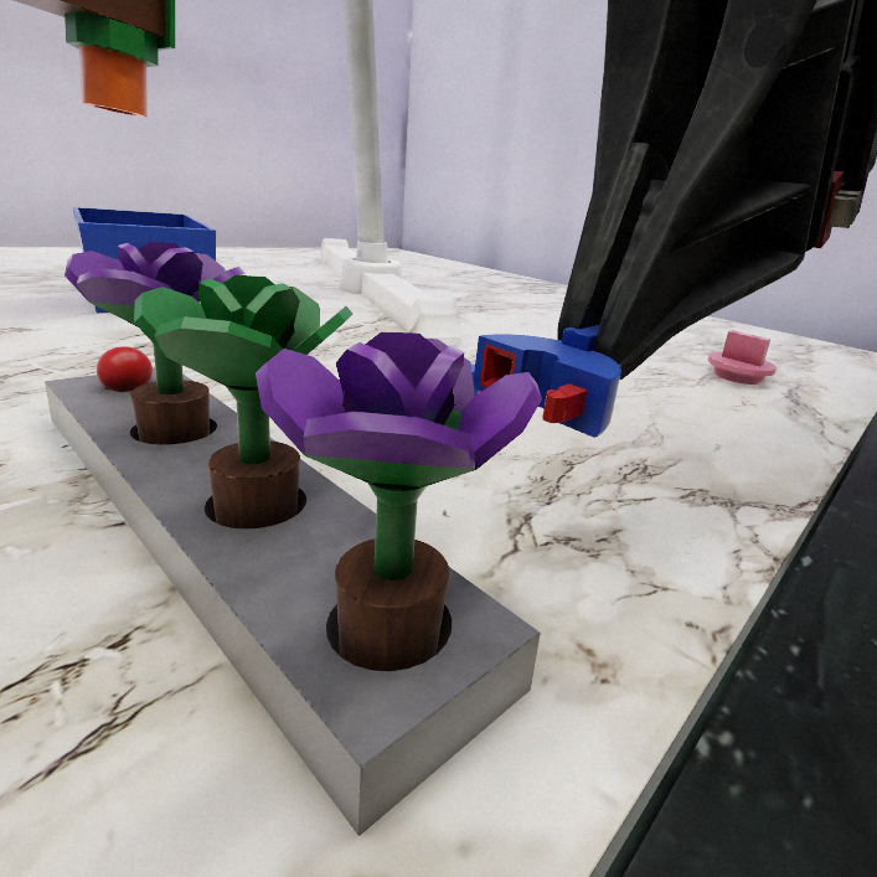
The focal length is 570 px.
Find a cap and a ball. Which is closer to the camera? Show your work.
Cap: at (751, 365), depth ≈ 37.5 cm
Ball: at (125, 375), depth ≈ 20.6 cm
Depths: 20.6 < 37.5
Answer: ball
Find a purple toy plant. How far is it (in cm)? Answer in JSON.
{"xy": [418, 406], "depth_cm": 8.7}
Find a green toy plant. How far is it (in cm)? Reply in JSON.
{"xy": [235, 345], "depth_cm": 11.5}
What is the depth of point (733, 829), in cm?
9.9
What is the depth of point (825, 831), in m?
0.10
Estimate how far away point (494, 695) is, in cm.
11.1
